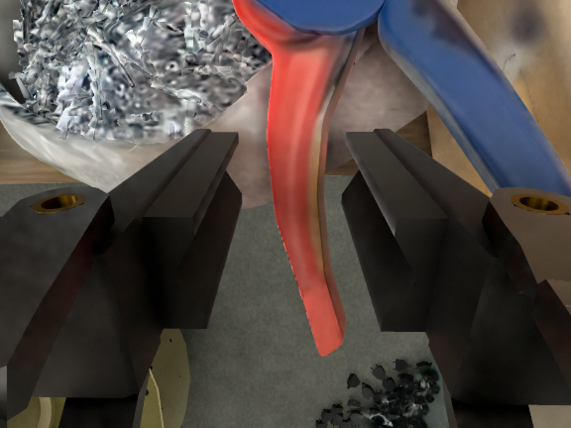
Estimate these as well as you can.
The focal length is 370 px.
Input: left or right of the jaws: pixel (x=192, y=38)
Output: It's left for pixel (x=192, y=38).
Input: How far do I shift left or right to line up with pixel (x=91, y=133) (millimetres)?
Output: About 68 millimeters left, I think.
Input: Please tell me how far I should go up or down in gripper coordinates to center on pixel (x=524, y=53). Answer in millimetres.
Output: It's 29 millimeters up in the gripper's frame.
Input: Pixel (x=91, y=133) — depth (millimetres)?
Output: 125 millimeters, roughly.
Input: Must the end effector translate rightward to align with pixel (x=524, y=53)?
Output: Yes.
